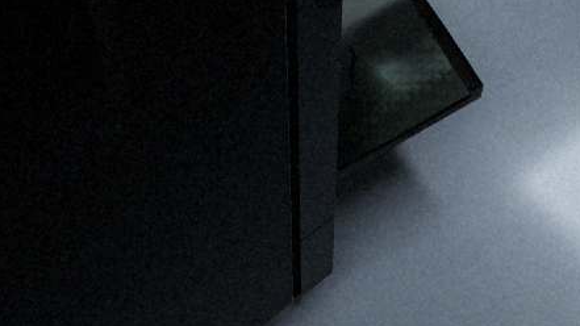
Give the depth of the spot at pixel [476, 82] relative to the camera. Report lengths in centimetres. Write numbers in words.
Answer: Thirty-four centimetres
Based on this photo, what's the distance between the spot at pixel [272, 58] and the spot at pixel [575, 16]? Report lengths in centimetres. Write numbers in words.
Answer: Nineteen centimetres
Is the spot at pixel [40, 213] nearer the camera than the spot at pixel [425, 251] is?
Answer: Yep
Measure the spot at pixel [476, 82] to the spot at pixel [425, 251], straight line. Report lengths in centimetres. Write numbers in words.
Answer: Five centimetres
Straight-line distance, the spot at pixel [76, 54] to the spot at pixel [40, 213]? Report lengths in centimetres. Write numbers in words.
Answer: Four centimetres
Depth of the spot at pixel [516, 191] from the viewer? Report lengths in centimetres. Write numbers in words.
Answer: Thirty-seven centimetres
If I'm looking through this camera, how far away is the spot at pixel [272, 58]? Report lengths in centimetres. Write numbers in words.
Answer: Twenty-four centimetres
